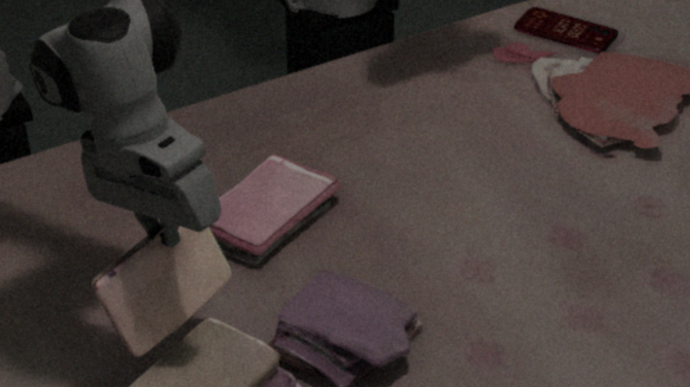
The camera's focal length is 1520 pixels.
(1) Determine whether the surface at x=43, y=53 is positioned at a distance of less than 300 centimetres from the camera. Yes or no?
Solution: Yes.
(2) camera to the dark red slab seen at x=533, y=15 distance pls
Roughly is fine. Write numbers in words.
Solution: Two hundred fifty-nine centimetres.
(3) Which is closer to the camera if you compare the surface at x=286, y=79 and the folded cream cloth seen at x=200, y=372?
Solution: The folded cream cloth seen at x=200, y=372.
